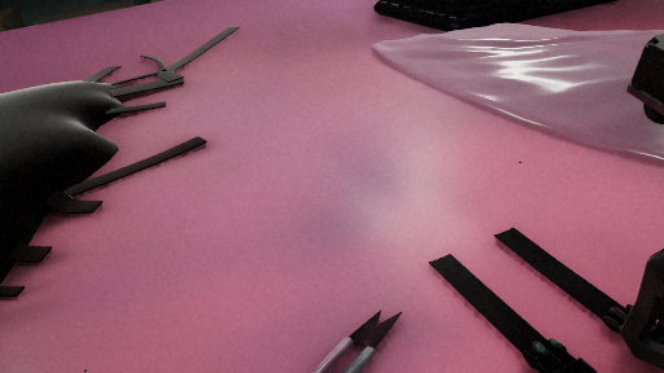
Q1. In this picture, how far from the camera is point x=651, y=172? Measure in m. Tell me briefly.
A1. Approximately 0.426 metres.

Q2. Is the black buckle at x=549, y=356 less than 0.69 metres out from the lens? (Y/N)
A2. Y

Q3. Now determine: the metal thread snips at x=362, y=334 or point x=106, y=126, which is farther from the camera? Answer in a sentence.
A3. I think point x=106, y=126.

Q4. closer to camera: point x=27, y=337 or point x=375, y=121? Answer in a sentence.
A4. Point x=27, y=337 is closer to the camera.

